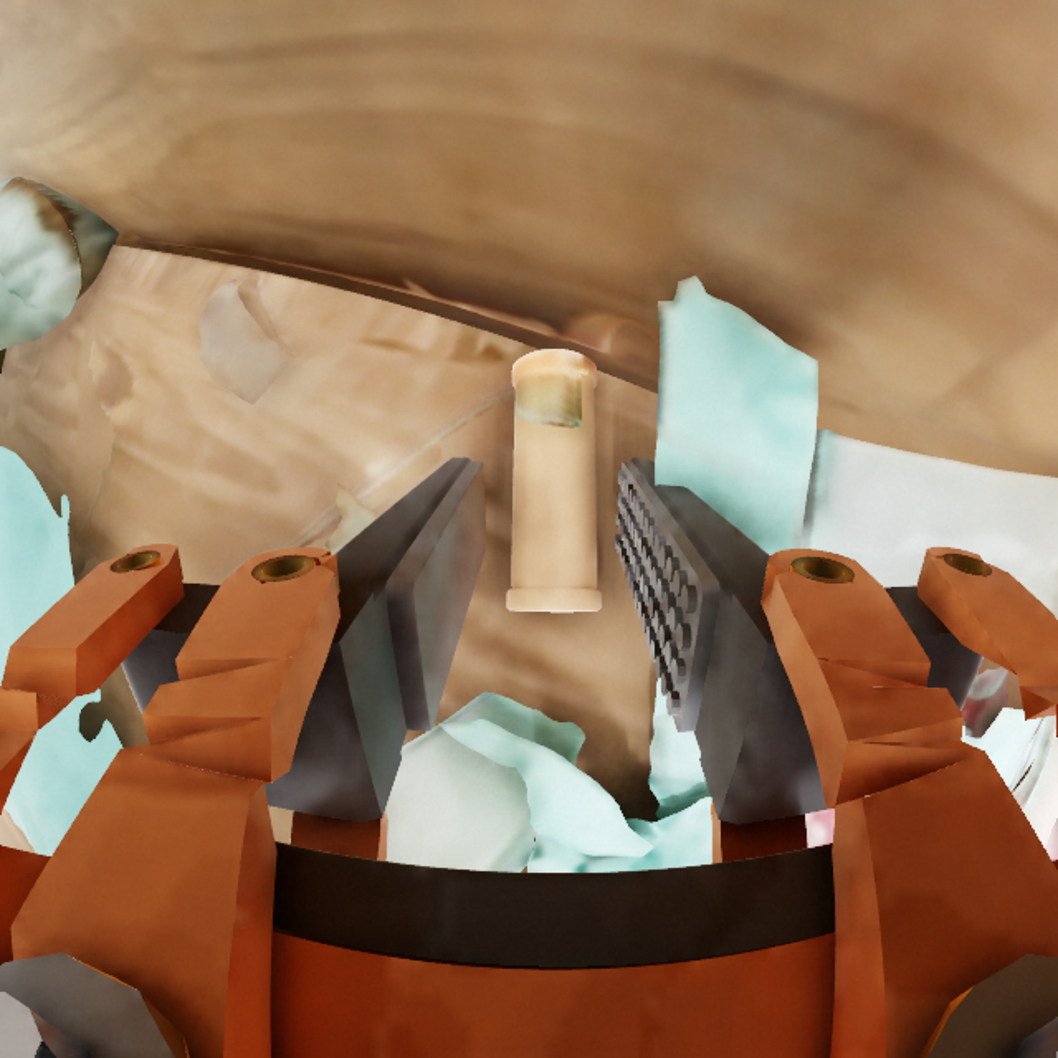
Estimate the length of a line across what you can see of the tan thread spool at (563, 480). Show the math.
Real size ≈ 1.9 cm
Edge pixels: (512, 480), (596, 480)
Apparent size = 596 − 512 = 84 px
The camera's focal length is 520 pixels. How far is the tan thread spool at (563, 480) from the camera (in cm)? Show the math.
Depth = focal length × real size / apparent size = 520 × 1.9 / 84 = 11.8 cm
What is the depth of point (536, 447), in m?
0.111
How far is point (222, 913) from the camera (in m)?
0.013
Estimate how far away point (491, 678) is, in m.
0.123
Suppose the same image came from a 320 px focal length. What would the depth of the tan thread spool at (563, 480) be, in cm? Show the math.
Depth = focal length × real size / apparent size = 320 × 1.9 / 84 = 7.2 cm
